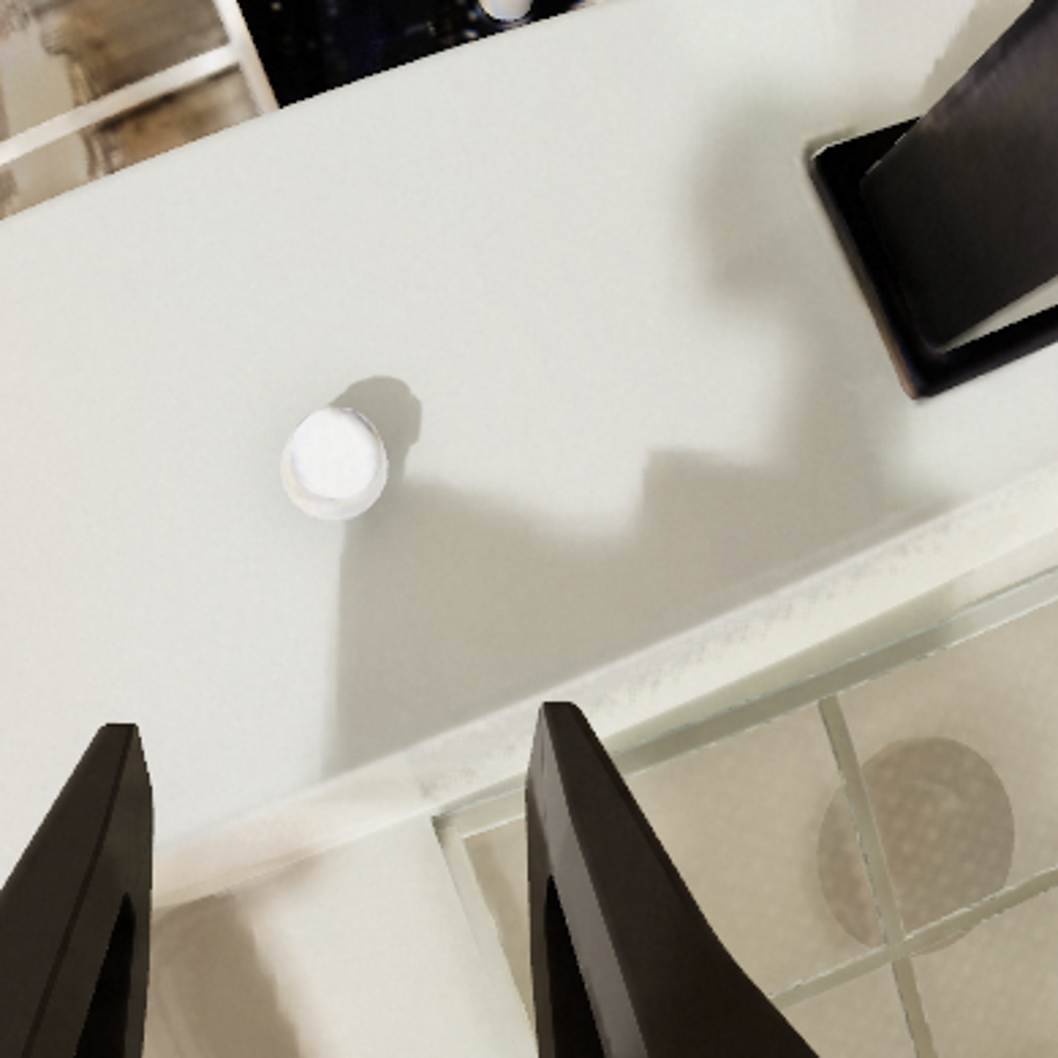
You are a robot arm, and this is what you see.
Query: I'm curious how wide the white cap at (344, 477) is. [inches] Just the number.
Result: 0.6
